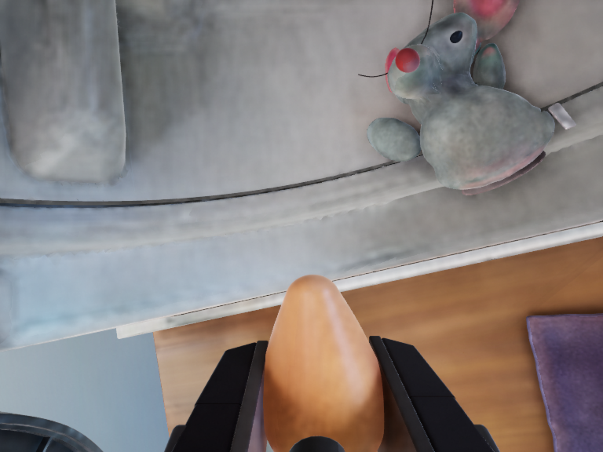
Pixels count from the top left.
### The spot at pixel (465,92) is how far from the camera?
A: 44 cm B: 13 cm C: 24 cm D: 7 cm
B

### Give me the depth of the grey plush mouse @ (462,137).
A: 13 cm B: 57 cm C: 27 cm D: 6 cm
A

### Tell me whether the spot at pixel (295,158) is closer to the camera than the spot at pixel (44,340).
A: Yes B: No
B

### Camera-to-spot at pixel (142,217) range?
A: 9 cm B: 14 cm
B

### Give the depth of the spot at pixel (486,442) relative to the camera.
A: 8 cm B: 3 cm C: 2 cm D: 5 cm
A

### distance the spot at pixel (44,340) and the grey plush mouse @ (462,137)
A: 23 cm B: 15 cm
B

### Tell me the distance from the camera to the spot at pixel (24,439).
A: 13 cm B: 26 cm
A

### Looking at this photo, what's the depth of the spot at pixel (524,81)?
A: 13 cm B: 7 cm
A

